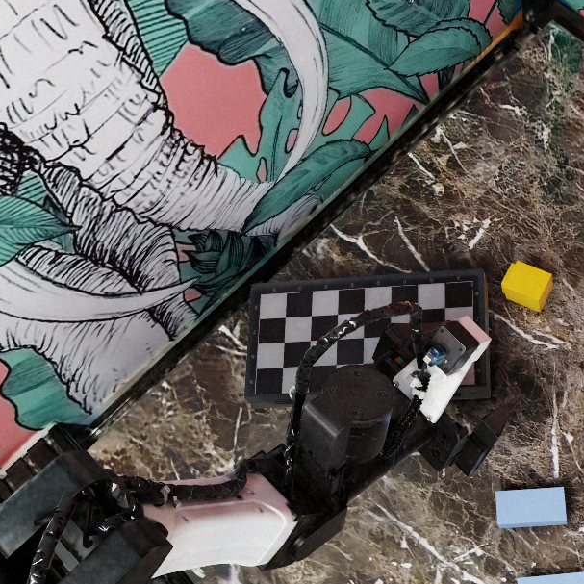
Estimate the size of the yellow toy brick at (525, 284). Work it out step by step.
Physical size: about 5.1 cm
Edge pixels: (504, 276), (549, 294)
Size in pixels = sqrt((549 - 504)^2 + (294 - 276)^2) = 48 px
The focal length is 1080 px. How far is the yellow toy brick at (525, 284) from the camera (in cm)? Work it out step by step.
Distance from the camera = focal length * physical size / size in pixels = 1080 * 5.1 / 48 = 114.8 cm
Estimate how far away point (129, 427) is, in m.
1.127
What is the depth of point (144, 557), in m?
0.633
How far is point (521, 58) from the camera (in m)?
1.211
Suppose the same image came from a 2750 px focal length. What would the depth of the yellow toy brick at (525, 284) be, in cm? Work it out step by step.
Distance from the camera = focal length * physical size / size in pixels = 2750 * 5.1 / 48 = 292.2 cm
